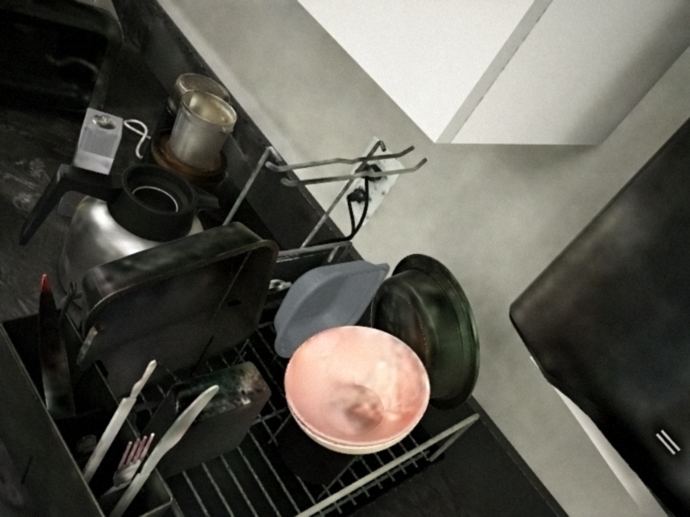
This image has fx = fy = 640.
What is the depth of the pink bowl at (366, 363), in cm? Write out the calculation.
Real size ≈ 14.9 cm
Edge pixels: (285, 386), (429, 386)
Size in the image = 429 - 285 = 144 px
Distance from the camera = focal length × real size / size in the image = 640 × 14.9 / 144 = 66.2 cm
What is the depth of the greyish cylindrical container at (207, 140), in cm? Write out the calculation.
Real size ≈ 10.5 cm
Edge pixels: (190, 165), (213, 94)
Size in the image = √((213 - 190)² + (165 - 94)²) = 75 px
Distance from the camera = focal length × real size / size in the image = 640 × 10.5 / 75 = 89.6 cm
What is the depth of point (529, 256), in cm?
79.1
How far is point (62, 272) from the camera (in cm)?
78.6
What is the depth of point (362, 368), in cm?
72.6
